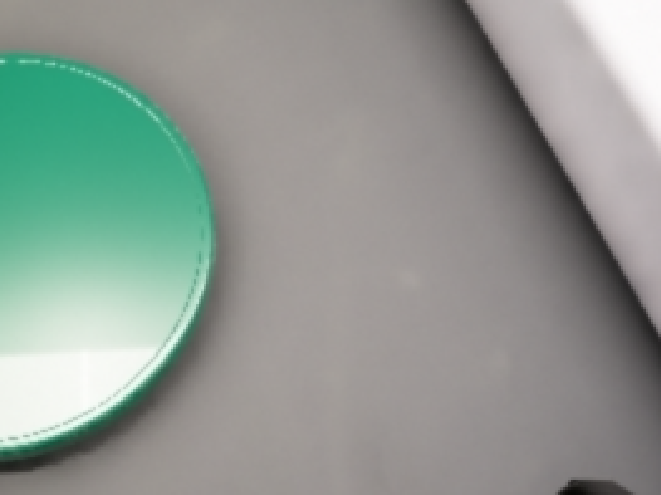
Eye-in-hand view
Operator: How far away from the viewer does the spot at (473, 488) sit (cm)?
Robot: 14.8 centimetres.
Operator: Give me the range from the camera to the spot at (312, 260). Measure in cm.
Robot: 16.3 centimetres.
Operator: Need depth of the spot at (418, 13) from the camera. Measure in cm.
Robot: 19.3 centimetres.
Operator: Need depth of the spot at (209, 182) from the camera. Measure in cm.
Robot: 16.7 centimetres.
